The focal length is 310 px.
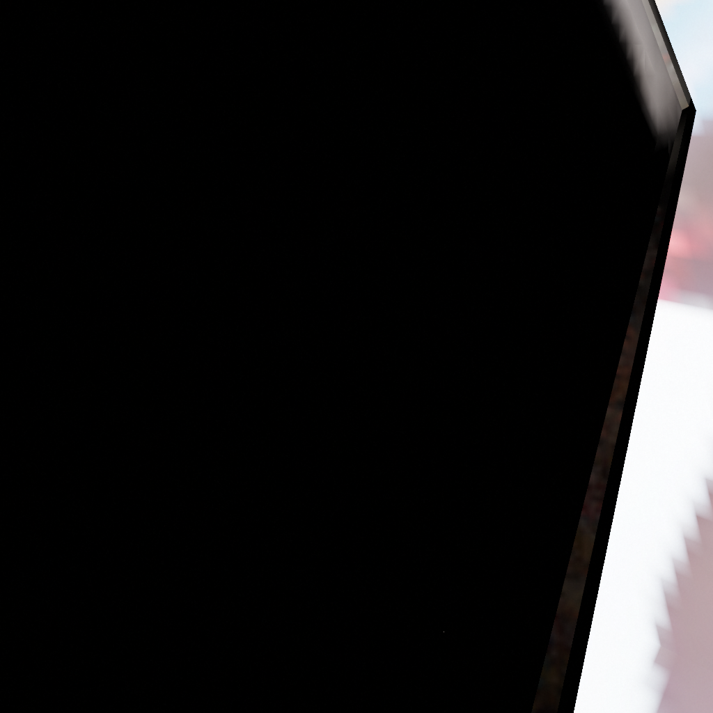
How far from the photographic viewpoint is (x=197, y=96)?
1.746ft

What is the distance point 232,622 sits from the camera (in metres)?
0.531

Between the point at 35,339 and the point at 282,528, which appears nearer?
the point at 35,339

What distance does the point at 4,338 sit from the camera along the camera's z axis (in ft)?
1.336

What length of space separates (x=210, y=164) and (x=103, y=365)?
1.246ft

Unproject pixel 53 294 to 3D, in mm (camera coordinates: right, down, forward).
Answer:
(-428, -88, 432)

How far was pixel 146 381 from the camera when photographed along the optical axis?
48.2 centimetres

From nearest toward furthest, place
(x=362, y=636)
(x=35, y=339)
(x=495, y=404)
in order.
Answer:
(x=35, y=339) → (x=362, y=636) → (x=495, y=404)

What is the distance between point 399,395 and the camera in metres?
0.724

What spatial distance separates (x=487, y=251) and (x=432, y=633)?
1015mm

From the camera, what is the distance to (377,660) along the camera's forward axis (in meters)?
0.670

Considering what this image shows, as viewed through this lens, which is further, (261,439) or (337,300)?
(337,300)

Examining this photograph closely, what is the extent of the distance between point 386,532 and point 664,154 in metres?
2.377

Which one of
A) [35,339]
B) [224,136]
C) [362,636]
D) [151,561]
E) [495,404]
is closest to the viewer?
[35,339]

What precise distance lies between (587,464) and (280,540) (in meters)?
1.149

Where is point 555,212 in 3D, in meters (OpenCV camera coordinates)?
(0.711, -0.512, 1.091)

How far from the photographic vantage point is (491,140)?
925 mm

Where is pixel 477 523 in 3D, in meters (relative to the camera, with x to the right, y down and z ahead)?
(0.331, 0.459, 0.839)

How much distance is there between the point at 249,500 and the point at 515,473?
0.779 meters

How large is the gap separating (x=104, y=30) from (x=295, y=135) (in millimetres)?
309

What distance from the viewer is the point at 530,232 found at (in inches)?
39.80

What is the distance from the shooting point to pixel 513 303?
95.2 centimetres

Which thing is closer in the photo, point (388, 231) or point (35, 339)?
point (35, 339)
